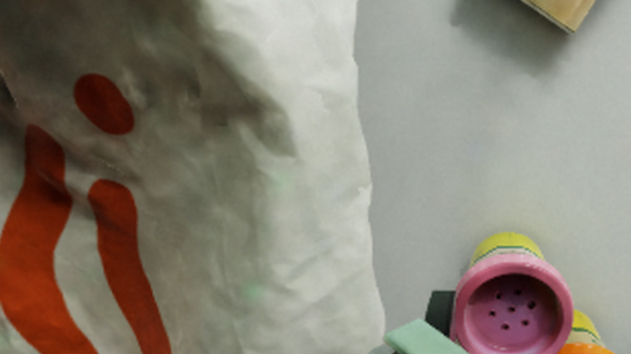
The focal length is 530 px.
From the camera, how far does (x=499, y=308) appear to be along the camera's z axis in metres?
0.207

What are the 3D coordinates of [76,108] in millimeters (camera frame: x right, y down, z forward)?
(-72, -22, 218)

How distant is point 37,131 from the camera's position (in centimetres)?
24.0

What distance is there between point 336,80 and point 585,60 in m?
0.119

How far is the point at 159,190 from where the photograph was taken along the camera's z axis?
217 millimetres

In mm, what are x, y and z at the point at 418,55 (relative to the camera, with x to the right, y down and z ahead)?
(48, -54, 239)

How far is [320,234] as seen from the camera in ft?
0.611

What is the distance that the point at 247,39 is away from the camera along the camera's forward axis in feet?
0.553

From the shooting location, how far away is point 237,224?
0.633ft

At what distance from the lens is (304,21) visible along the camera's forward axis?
0.174 meters

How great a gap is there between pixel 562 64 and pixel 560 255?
0.093 m

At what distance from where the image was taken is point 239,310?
19.5 centimetres

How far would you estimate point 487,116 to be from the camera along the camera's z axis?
235mm

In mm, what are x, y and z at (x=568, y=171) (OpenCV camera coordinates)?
(120, -3, 229)
